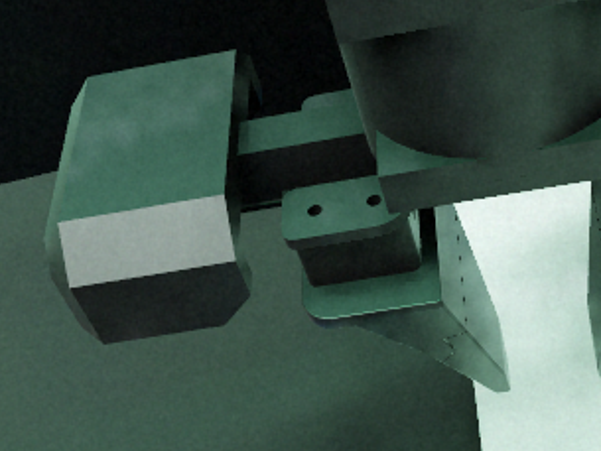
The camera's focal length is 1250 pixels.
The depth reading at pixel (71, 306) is 25.6 centimeters.
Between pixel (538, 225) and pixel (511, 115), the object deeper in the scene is pixel (538, 225).
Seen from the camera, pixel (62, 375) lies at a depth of 45.2 centimeters.
